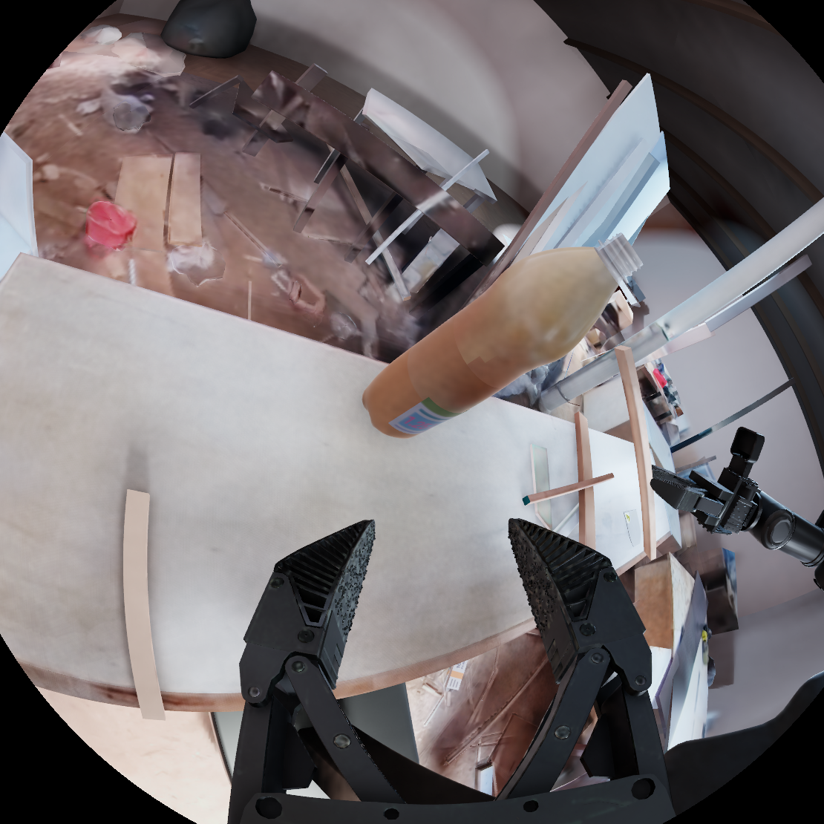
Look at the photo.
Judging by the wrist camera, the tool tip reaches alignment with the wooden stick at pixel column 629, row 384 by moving up.
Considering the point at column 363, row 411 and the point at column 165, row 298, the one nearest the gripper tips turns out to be the point at column 363, row 411.
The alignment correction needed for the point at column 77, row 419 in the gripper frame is 12 inches left and 1 inch up.
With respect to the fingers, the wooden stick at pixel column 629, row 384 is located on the right.
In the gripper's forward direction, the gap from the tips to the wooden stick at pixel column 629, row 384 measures 8 inches.
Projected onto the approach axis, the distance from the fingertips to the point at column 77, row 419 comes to 1 inch.
